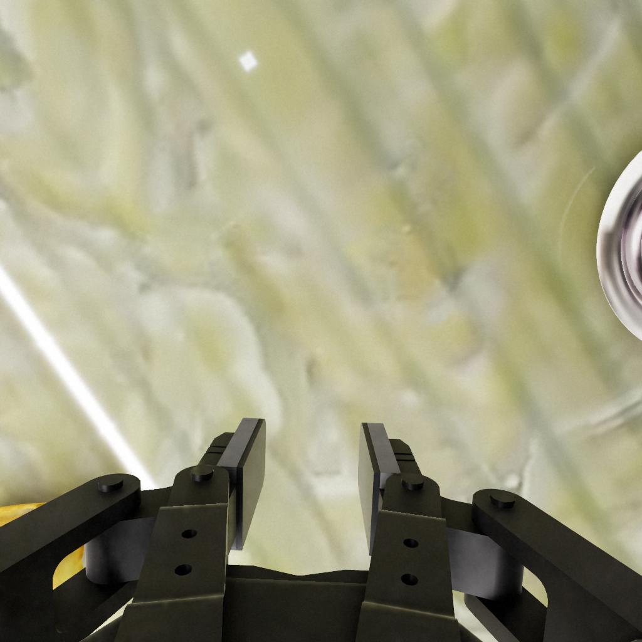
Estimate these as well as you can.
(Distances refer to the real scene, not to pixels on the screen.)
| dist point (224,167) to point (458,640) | 21.2 centimetres |
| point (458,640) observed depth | 5.7 centimetres |
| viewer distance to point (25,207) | 23.7 centimetres |
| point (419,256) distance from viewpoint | 22.8 centimetres |
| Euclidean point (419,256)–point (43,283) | 18.7 centimetres |
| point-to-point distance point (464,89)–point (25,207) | 21.5 centimetres |
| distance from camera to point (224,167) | 22.8 centimetres |
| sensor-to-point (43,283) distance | 24.3 centimetres |
